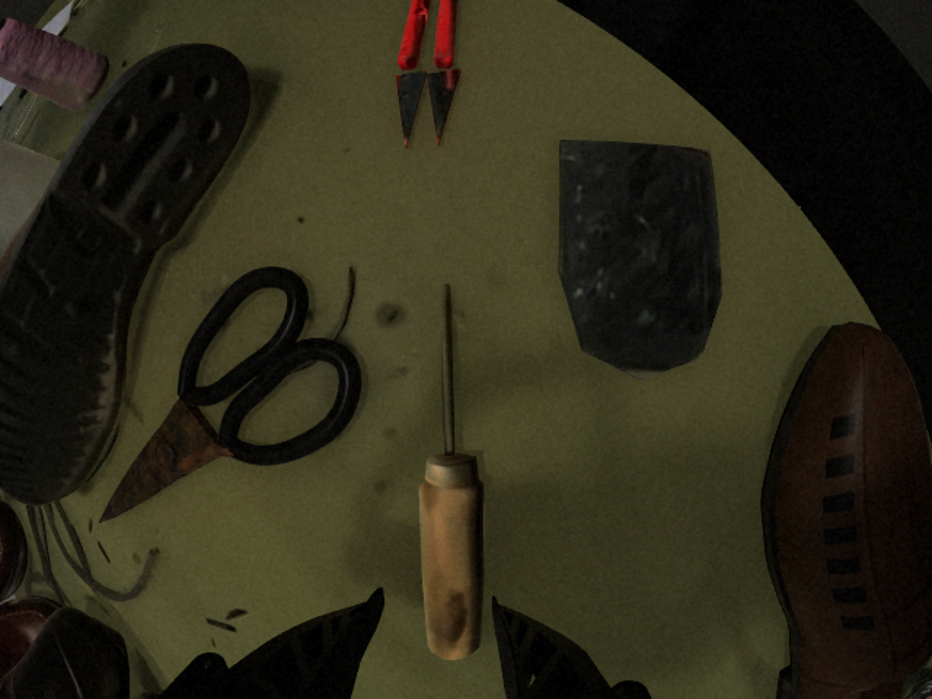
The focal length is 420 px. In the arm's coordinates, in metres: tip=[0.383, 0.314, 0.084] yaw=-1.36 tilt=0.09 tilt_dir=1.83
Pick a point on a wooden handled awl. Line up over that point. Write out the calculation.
Wooden handled awl: pixel (460, 610)
Spot straight below the gripper: (442, 577)
Offset right in the image: about 0.007 m
Offset up in the image: about -0.016 m
Image right, in the arm's axes = (cos(yaw), sin(yaw)) = (cos(-1.36), sin(-1.36)) = (0.209, -0.978)
Image up, in the arm's axes = (-sin(yaw), cos(yaw)) = (0.978, 0.209)
Move = offset right * image right + offset up * image up = 0.007 * (0.209, -0.978) + (-0.016) * (0.978, 0.209) = (-0.014, -0.010) m
Goal = tip + move = (0.383, 0.314) + (-0.014, -0.010) = (0.369, 0.304) m
Length of the move = sqrt((-0.014)^2 + (-0.010)^2) = 0.017 m
Lined up to begin with (within 0.02 m)? 0.017 < 0.02, so yes
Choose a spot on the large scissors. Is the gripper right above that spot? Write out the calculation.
Large scissors: pixel (195, 437)
Spot straight below the gripper: (442, 577)
Offset right in the image: about -0.114 m
Offset up in the image: about 0.042 m
Image right, in the arm's axes = (cos(yaw), sin(yaw)) = (cos(-1.36), sin(-1.36)) = (0.209, -0.978)
Image up, in the arm's axes = (-sin(yaw), cos(yaw)) = (0.978, 0.209)
Move = offset right * image right + offset up * image up = -0.114 * (0.209, -0.978) + 0.042 * (0.978, 0.209) = (0.017, 0.120) m
Goal = tip + move = (0.383, 0.314) + (0.017, 0.120) = (0.400, 0.434) m
Length of the move = sqrt(0.017^2 + 0.120^2) = 0.121 m
Lined up (within 0.02 m)? 0.121 >= 0.02, so no
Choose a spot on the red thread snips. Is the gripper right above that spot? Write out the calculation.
Red thread snips: pixel (439, 86)
Spot straight below the gripper: (442, 577)
Offset right in the image: about -0.005 m
Offset up in the image: about 0.191 m
Image right, in the arm's axes = (cos(yaw), sin(yaw)) = (cos(-1.36), sin(-1.36)) = (0.209, -0.978)
Image up, in the arm's axes = (-sin(yaw), cos(yaw)) = (0.978, 0.209)
Move = offset right * image right + offset up * image up = -0.005 * (0.209, -0.978) + 0.191 * (0.978, 0.209) = (0.186, 0.045) m
Goal = tip + move = (0.383, 0.314) + (0.186, 0.045) = (0.569, 0.359) m
Length of the move = sqrt(0.186^2 + 0.045^2) = 0.191 m
Lined up (within 0.02 m)? 0.191 >= 0.02, so no
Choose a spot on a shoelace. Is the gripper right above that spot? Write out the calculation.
Shoelace: pixel (143, 580)
Spot straight below the gripper: (442, 577)
Offset right in the image: about -0.185 m
Offset up in the image: about -0.057 m
Image right, in the arm's axes = (cos(yaw), sin(yaw)) = (cos(-1.36), sin(-1.36)) = (0.209, -0.978)
Image up, in the arm's axes = (-sin(yaw), cos(yaw)) = (0.978, 0.209)
Move = offset right * image right + offset up * image up = -0.185 * (0.209, -0.978) + (-0.057) * (0.978, 0.209) = (-0.094, 0.169) m
Goal = tip + move = (0.383, 0.314) + (-0.094, 0.169) = (0.289, 0.483) m
Length of the move = sqrt((-0.094)^2 + 0.169^2) = 0.193 m
Lined up (within 0.02 m)? 0.193 >= 0.02, so no
